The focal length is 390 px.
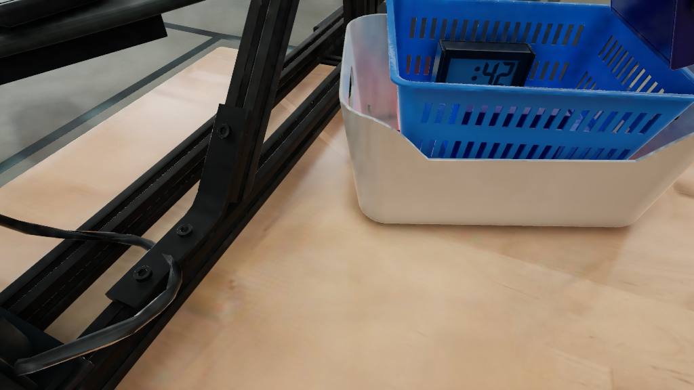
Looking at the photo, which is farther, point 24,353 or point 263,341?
point 263,341

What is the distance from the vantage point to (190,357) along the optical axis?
18.7 centimetres

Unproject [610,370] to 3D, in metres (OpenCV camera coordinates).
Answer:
(0.120, 0.080, 0.179)

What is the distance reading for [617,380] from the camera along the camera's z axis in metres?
0.175

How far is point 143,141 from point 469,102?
255mm

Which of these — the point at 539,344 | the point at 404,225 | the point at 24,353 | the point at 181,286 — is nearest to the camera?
the point at 24,353

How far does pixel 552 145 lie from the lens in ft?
0.702

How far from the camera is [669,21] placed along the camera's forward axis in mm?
135

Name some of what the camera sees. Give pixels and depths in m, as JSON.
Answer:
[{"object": "blue container", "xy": [416, 117], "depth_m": 0.203}]

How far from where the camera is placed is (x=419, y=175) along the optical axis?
207 millimetres

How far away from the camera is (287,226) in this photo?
0.246 m

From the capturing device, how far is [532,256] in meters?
0.225

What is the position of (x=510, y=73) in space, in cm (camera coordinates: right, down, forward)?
(11.2, -8.3, 26.8)

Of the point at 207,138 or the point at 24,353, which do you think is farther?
the point at 207,138

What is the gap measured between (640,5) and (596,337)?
148mm

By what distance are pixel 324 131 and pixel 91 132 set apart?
0.194 m

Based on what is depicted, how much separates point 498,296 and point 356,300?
7.5cm

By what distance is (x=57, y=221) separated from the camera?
0.254 m
